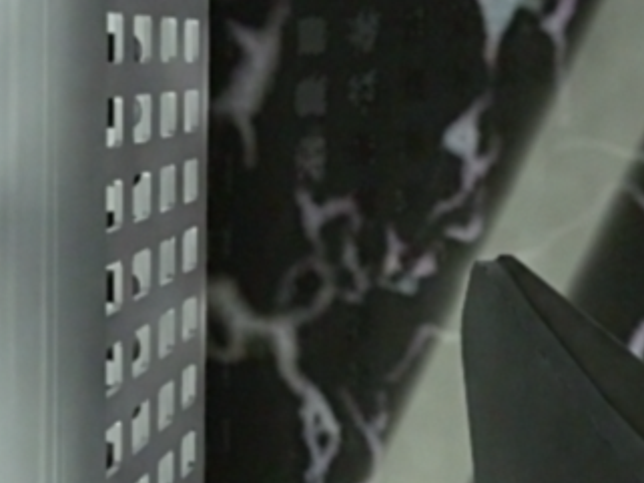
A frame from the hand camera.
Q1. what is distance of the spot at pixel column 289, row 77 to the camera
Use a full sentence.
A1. In camera coordinates, the spot at pixel column 289, row 77 has a depth of 0.266m.

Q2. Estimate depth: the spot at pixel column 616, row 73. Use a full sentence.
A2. The spot at pixel column 616, row 73 lies at roughly 0.245m from the camera.

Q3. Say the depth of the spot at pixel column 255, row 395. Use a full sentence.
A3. The camera is separated from the spot at pixel column 255, row 395 by 0.275m.

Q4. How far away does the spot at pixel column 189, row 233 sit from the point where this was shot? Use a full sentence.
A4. The z-distance from the camera to the spot at pixel column 189, row 233 is 0.266m.

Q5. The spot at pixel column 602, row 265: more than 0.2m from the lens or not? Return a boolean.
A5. true

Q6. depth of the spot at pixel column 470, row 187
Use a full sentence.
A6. From the lens, the spot at pixel column 470, row 187 is about 0.256m away.

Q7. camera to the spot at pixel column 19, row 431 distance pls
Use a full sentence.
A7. From where the picture was taken, the spot at pixel column 19, row 431 is about 0.168m away.

